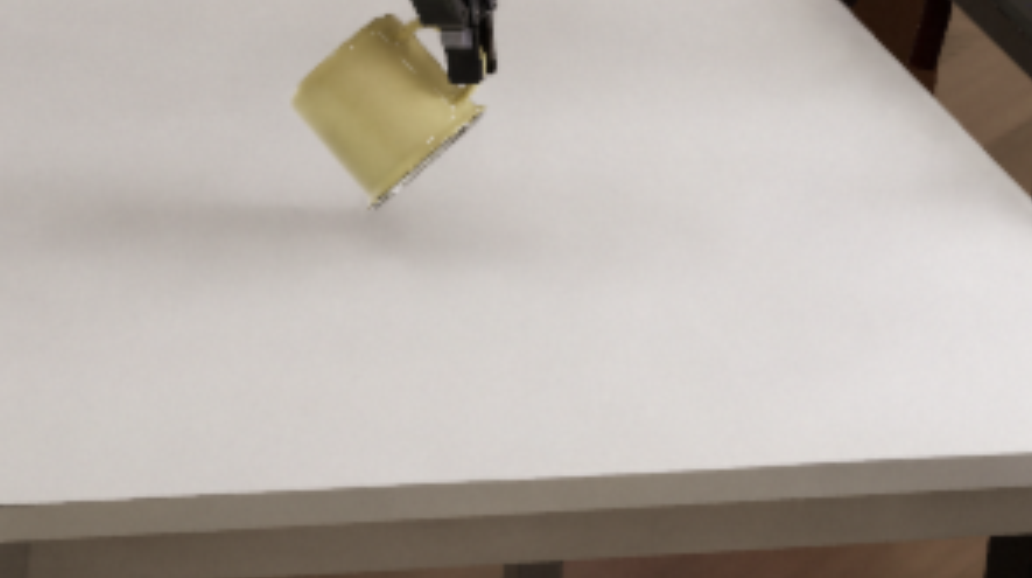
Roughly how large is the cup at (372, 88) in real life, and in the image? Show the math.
Actual size ≈ 8.9 cm
Endpoints: (339, 49), (434, 160)
Size in pixels = √((434 - 339)² + (160 - 49)²) = 146 px
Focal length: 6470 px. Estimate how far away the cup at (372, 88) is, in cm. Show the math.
Depth = focal length · actual size / size in pixels = 6470 · 8.9 / 146 = 394.4 cm
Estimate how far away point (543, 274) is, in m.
3.952
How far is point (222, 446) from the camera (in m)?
3.662
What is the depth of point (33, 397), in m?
3.701
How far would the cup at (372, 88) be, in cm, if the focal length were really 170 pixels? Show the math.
Depth = focal length · actual size / size in pixels = 170 · 8.9 / 146 = 10.4 cm
